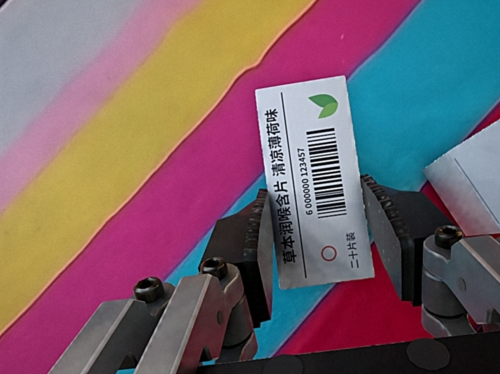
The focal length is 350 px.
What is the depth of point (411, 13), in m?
0.18
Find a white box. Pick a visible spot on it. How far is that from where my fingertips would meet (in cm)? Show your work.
Where the fingertips would meet: pixel (314, 194), depth ≈ 13.9 cm
White box: pixel (298, 203), depth ≈ 12.4 cm
Forward = object depth - fingertip depth = 12.4 - 13.9 = -1.5 cm
Right of the fingertips ≈ -0.6 cm
Down from the fingertips ≈ 0.4 cm
Distance = √(forward² + right² + down²) = √((-1.5)² + (-0.6)² + 0.4²) = 1.7 cm
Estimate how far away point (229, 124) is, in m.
0.18
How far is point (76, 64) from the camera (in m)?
0.19
